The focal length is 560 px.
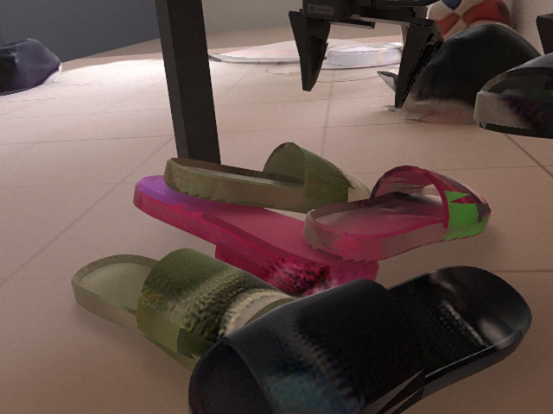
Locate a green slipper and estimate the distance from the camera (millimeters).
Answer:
[301,177], 635 millimeters

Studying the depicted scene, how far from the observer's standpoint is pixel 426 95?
104.1 centimetres

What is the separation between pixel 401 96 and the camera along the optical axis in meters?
0.547

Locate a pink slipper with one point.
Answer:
[354,224]

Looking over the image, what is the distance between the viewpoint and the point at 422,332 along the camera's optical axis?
372 mm

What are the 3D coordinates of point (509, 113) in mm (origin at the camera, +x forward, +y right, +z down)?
(348, 144, -58)

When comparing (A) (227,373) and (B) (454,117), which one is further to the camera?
(B) (454,117)

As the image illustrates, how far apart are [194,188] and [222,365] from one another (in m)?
0.196

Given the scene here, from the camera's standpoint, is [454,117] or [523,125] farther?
[454,117]

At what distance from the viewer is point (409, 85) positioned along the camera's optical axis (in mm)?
558

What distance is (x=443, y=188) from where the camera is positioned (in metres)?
0.499

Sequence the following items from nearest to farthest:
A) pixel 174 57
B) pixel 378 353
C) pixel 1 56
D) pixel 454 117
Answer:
pixel 378 353 → pixel 174 57 → pixel 454 117 → pixel 1 56

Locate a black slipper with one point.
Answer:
[291,367]

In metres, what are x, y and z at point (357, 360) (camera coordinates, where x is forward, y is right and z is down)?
(0.305, 0.044, 0.084)

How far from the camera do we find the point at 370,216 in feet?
1.655

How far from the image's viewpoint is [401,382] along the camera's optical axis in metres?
0.310

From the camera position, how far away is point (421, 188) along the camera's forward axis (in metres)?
0.609

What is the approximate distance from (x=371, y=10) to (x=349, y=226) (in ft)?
0.696

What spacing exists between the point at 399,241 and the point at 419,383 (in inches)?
6.04

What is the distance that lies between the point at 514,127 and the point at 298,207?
0.241 meters
